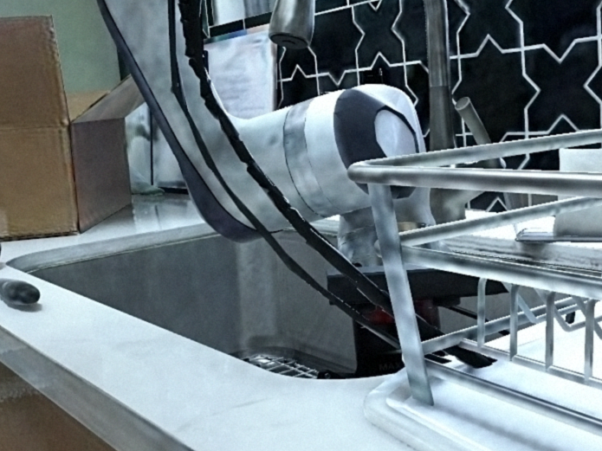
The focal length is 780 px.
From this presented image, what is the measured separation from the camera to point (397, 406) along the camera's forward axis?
1.316 ft

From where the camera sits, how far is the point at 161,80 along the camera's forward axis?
1.894 feet

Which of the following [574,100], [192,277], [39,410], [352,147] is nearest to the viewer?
[352,147]

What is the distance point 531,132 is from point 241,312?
0.526 m

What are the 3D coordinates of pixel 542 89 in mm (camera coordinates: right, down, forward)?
(295, -166, 943)

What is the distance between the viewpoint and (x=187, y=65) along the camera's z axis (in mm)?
595

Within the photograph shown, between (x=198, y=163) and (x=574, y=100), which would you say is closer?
(x=198, y=163)

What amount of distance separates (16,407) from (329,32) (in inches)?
30.40

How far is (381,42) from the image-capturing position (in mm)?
1162

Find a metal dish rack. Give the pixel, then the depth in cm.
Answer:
(387, 172), 36.2 cm

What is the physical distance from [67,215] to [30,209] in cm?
5.4

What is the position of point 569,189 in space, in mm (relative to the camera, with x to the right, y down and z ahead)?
(96, -13, 274)

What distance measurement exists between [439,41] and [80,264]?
567mm

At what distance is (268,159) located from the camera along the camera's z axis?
59.8cm

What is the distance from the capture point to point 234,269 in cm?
122.1

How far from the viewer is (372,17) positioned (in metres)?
1.170

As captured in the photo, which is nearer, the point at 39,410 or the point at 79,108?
the point at 39,410

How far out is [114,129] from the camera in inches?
57.10
